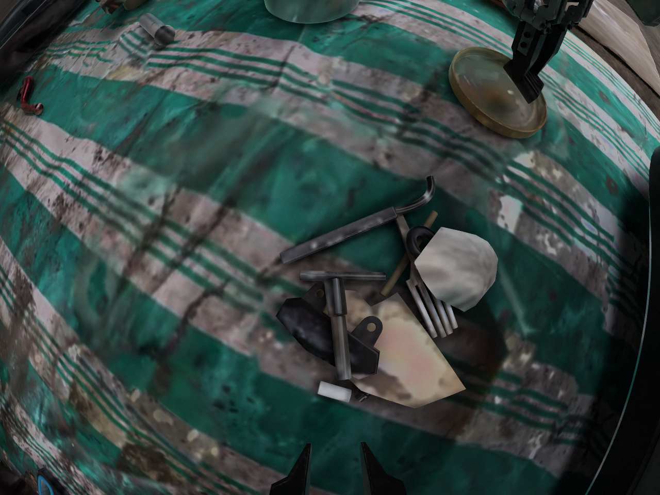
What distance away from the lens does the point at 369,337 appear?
0.555 feet

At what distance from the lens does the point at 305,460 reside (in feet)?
0.304

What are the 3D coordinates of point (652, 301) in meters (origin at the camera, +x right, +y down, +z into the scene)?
(0.279, 0.047, 0.134)

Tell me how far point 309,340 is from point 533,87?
26.9cm

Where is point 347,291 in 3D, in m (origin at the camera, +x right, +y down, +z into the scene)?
(0.012, 0.029, 0.191)

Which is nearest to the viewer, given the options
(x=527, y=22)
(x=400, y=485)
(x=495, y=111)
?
(x=400, y=485)

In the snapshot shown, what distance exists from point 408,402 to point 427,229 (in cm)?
11.5

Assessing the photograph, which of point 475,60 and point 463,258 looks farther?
point 475,60

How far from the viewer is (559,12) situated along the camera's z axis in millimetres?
102

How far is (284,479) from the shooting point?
0.259ft

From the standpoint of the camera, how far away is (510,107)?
0.223 m

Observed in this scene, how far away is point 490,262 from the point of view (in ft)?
0.594

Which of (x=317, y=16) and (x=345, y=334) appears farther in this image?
(x=317, y=16)

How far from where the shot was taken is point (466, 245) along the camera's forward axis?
17.8 centimetres

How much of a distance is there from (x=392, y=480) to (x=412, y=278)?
12.7 centimetres

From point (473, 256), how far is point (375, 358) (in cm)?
9.3

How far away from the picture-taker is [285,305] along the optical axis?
0.183 metres
